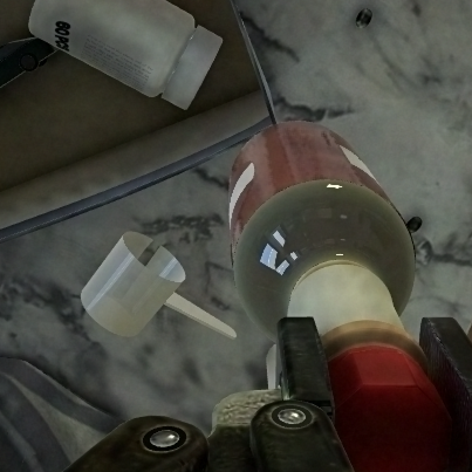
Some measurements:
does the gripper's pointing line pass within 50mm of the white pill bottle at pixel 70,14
nope
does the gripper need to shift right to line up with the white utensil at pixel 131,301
nope
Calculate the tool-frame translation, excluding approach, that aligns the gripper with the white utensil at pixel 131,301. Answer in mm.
82mm to the left, 111mm down
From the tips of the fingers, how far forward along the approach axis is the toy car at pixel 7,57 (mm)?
321mm
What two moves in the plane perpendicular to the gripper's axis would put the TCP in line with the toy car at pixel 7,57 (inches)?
5.7in to the left, 1.1in up
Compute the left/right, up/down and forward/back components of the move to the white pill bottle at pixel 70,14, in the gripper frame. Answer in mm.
104mm to the left, 53mm up, 296mm forward
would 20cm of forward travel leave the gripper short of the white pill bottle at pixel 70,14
yep
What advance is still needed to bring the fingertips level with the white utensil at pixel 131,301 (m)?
0.306m
